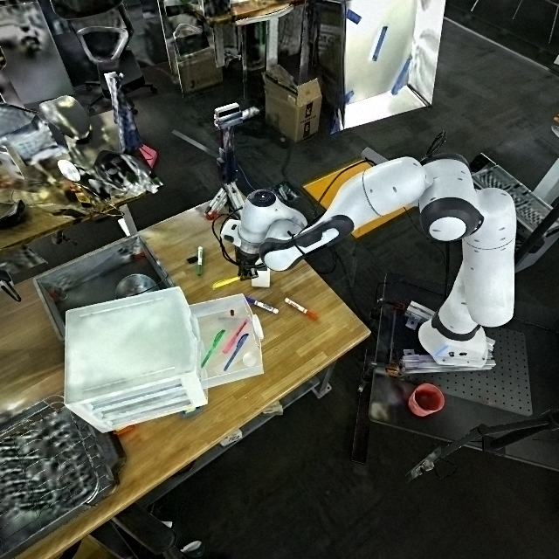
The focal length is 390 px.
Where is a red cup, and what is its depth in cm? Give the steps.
Position in the image: (429, 397)
Edges: (414, 413), (438, 388)
Span in the image = √((438 - 414)² + (413 - 388)²) = 35 px
True span ≈ 11.0 cm
Depth = focal length · true span / span in the image = 390 · 11.0 / 35 = 122.6 cm
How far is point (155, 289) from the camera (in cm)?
138.3
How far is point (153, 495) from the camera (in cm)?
159.9
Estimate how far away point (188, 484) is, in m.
1.762
